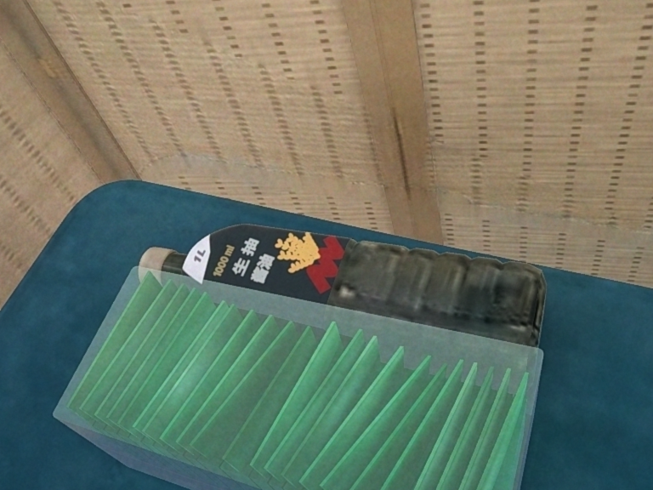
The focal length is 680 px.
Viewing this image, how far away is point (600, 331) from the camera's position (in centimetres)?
43.0

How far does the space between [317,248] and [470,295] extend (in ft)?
0.329

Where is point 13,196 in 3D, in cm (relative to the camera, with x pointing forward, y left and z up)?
(101.0, 46.7, 7.2)

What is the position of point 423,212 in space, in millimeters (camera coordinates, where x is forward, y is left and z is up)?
(1100, -158, 53)

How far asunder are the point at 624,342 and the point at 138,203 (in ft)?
1.283

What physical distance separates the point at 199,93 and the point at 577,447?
735mm

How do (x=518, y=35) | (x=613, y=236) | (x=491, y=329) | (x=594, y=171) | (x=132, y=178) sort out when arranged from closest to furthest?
(x=491, y=329), (x=518, y=35), (x=594, y=171), (x=613, y=236), (x=132, y=178)

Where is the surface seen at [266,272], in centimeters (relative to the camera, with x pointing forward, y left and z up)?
(42.4, 3.8, -1.7)

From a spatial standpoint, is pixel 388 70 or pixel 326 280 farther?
pixel 388 70

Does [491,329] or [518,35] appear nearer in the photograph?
[491,329]

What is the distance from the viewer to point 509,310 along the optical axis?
377mm

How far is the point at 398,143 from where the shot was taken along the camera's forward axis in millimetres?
975

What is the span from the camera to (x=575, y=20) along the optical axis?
2.490 feet

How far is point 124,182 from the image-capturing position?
598 millimetres

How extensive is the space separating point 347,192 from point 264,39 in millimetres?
318

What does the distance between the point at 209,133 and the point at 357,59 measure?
0.287m

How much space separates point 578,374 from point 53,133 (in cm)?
86.7

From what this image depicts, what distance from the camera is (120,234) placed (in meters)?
0.561

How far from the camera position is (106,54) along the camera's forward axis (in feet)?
3.044

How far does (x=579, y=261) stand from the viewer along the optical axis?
114.6 centimetres

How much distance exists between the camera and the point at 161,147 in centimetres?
107.7

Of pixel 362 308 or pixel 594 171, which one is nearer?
pixel 362 308

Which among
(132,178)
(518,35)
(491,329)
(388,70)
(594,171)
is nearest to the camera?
(491,329)
